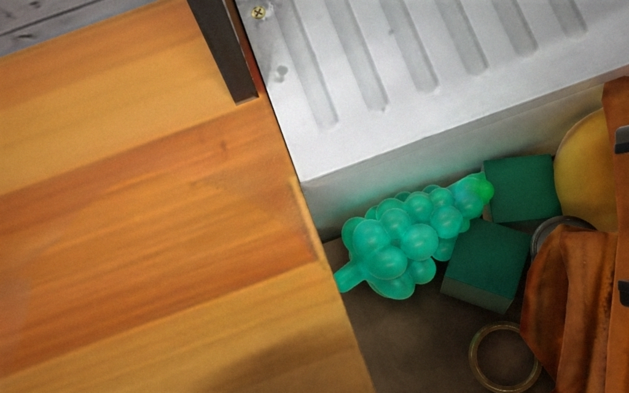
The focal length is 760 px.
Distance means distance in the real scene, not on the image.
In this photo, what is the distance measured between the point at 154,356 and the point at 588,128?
0.628 ft

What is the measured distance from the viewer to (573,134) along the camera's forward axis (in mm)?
314

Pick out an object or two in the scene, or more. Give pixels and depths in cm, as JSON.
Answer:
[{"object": "green toy", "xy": [403, 242], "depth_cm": 30.8}, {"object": "ring", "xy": [475, 366], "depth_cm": 32.2}, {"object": "green block", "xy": [491, 253], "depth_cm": 31.5}]

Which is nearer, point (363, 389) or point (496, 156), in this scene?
point (363, 389)

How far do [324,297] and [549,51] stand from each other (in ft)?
0.38

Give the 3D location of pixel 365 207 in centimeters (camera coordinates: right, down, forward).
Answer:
(2.3, 0.5, 33.8)

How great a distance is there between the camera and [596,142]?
301mm

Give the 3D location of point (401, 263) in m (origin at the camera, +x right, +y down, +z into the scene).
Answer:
(0.035, 0.027, 0.303)

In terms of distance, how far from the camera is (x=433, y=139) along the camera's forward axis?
0.859 ft

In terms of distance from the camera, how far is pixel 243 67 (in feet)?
0.79

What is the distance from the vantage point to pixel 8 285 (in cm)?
25.5

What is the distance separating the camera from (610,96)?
0.890 ft

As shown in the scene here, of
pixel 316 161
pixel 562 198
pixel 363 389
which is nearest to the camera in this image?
pixel 363 389

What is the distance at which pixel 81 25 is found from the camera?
0.28 metres

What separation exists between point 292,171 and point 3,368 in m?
0.11

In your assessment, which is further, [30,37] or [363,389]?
[30,37]

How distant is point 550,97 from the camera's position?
0.26m

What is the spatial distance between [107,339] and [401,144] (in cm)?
11.6
